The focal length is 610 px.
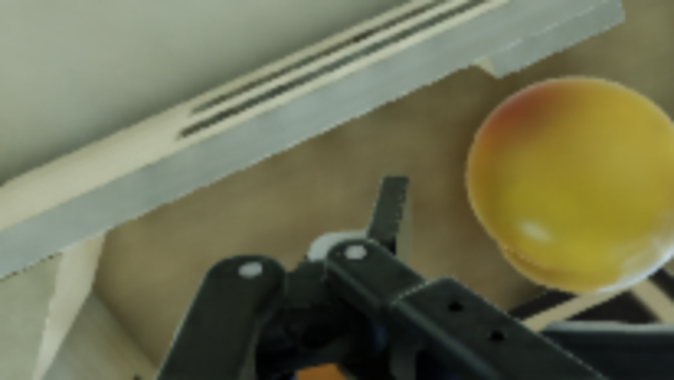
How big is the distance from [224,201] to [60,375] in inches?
2.31

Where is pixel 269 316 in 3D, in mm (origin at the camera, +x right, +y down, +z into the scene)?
(-10, 22, 108)

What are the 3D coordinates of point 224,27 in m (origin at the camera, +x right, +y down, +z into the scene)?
(-0.028, -0.043, 0.173)

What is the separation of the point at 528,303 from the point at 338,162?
83 millimetres

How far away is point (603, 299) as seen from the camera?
185 millimetres

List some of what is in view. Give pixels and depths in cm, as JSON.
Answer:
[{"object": "yellow round fruit", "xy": [610, 211], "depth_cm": 13.1}]

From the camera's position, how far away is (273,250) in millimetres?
192

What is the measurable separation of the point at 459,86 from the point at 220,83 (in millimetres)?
68

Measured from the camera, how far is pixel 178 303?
0.197 meters

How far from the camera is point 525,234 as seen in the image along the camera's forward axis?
14.4 cm

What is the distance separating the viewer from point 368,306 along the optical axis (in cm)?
10.3

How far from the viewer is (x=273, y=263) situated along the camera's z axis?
0.116 meters

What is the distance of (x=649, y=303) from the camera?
6.84 inches

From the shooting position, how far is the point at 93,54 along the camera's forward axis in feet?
0.570
